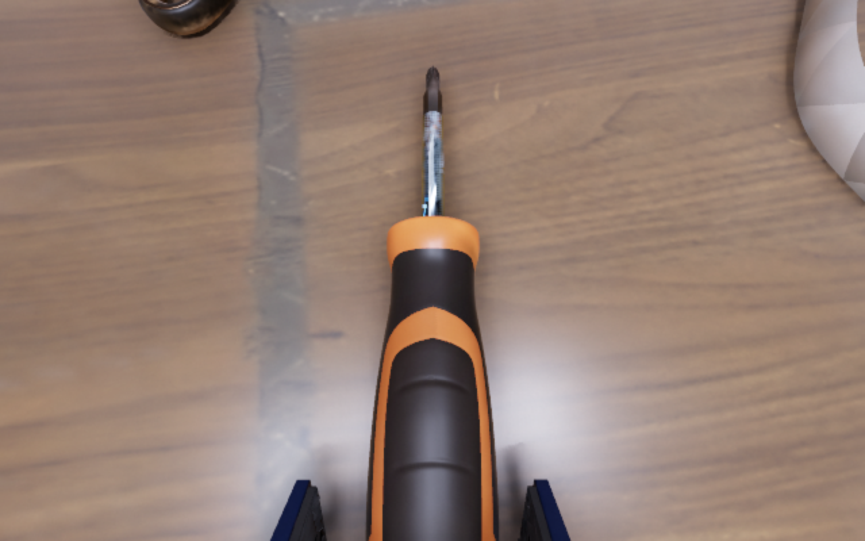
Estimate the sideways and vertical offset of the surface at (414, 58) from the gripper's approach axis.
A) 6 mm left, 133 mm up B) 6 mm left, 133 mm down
A
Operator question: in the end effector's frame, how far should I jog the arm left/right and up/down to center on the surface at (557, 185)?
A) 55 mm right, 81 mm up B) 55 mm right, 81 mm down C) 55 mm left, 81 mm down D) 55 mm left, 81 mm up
A
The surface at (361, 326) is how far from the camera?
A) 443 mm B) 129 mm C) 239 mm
B
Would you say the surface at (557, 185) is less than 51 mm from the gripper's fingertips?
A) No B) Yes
A
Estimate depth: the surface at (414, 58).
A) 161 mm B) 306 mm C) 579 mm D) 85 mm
A
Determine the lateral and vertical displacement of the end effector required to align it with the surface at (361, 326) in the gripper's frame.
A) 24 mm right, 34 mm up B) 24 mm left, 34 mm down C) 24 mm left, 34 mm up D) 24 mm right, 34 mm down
C
